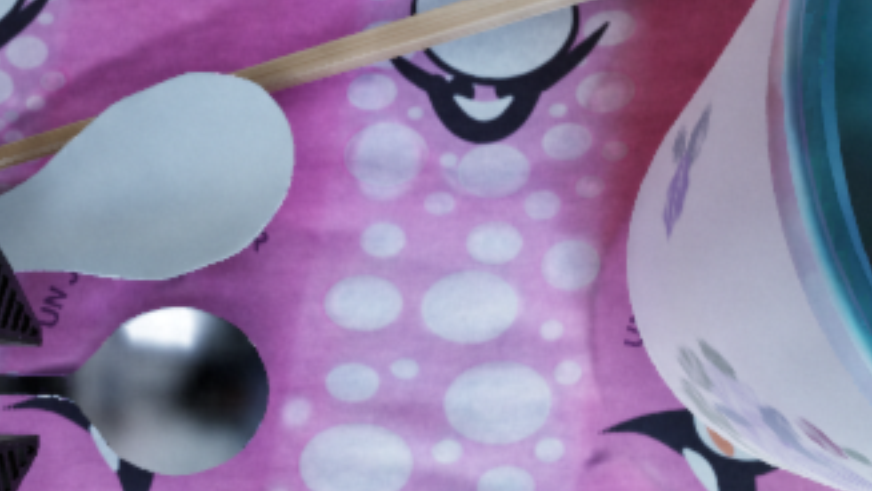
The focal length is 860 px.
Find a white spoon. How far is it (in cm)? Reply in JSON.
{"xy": [126, 220], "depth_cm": 21.4}
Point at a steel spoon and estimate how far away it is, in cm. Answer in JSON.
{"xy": [150, 385], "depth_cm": 21.1}
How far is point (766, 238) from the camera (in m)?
0.113
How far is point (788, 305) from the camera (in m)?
0.112
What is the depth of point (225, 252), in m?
0.198
